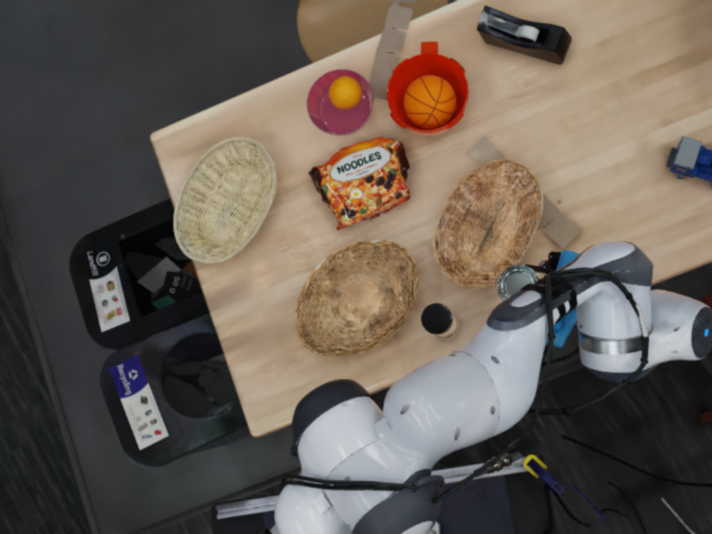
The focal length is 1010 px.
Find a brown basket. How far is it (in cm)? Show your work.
Location: (526, 229)
Edge pixels: (457, 284), (518, 162)
Apparent size = √((518 - 457)² + (284 - 162)²) = 136 px
Actual size ≈ 22.8 cm
Depth = focal length × actual size / apparent size = 1010 × 22.8 / 136 = 169.3 cm
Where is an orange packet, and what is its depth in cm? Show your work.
Location: (346, 184)
Edge pixels: (322, 201), (406, 158)
Apparent size = √((406 - 322)² + (201 - 158)²) = 94 px
Actual size ≈ 16.4 cm
Depth = focal length × actual size / apparent size = 1010 × 16.4 / 94 = 176.2 cm
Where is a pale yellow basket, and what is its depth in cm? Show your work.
Location: (219, 252)
Edge pixels: (191, 259), (257, 141)
Apparent size = √((257 - 191)² + (259 - 141)²) = 135 px
Actual size ≈ 23.8 cm
Depth = focal length × actual size / apparent size = 1010 × 23.8 / 135 = 178.1 cm
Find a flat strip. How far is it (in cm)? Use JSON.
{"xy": [554, 229], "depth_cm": 169.9}
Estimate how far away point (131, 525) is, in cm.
280.1
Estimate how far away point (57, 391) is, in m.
2.895
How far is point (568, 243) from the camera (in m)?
1.684
